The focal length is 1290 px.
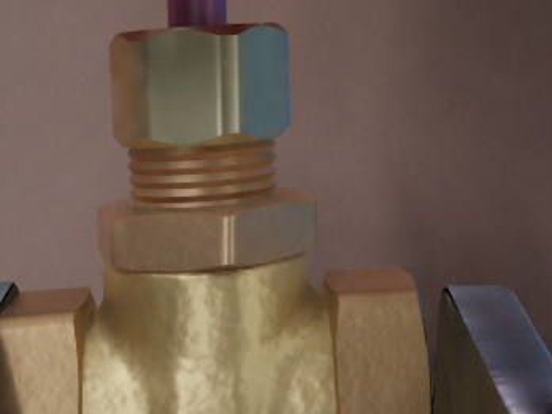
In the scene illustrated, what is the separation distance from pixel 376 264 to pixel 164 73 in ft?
0.355

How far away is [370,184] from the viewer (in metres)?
0.213

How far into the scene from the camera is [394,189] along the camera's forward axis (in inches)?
8.39

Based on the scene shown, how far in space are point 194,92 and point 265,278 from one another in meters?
0.017

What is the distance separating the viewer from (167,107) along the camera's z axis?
0.108m

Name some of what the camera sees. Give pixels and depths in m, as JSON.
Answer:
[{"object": "brass valve", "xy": [254, 387], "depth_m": 0.107}]

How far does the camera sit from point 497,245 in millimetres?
212

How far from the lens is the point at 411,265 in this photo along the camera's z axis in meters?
0.211

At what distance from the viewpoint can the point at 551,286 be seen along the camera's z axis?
0.211 m

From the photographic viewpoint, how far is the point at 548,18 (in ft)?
0.722

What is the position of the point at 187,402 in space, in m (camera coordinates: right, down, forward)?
(-0.007, 0.016, 0.106)

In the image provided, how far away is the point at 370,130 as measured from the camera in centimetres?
21.5

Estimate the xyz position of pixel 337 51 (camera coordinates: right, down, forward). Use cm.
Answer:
(1.0, -2.6, 21.8)
